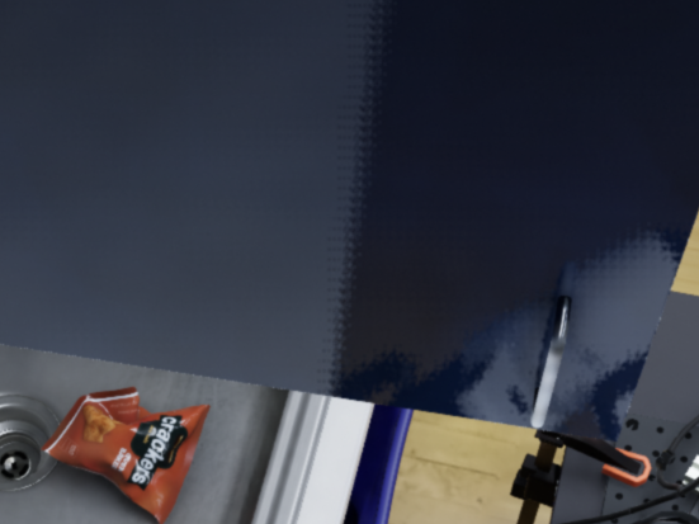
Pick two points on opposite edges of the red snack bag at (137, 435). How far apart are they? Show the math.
Actual span ~ 13.4 cm
Endpoints: (78, 398), (188, 467)
Span in the image = sqrt((188 - 78)**2 + (467 - 398)**2) = 130 px
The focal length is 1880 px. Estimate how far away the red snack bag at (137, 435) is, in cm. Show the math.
Distance from the camera = focal length * actual span / span in the image = 1880 * 13.4 / 130 = 193.8 cm
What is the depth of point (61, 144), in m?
1.001
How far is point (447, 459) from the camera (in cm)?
274.2
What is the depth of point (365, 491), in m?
2.625
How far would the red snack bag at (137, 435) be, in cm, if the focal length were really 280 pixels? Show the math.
Distance from the camera = focal length * actual span / span in the image = 280 * 13.4 / 130 = 28.9 cm
